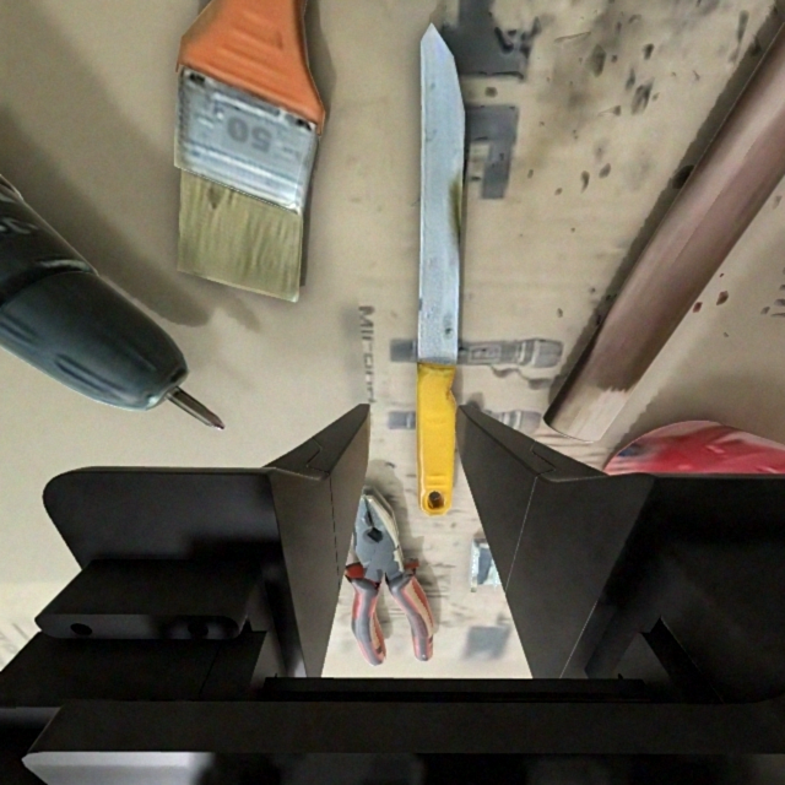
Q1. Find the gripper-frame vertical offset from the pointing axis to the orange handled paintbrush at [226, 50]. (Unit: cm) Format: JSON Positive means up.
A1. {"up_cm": 12.1}

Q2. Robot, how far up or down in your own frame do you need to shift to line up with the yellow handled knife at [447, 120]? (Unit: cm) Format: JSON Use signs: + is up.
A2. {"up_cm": 10.3}

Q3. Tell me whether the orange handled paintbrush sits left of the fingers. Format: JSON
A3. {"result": true}

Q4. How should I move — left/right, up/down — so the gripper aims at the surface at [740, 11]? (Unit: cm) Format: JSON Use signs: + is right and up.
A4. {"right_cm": 12.0, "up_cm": 13.6}

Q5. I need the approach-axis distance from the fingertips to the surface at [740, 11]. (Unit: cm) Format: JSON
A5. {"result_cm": 5.9}

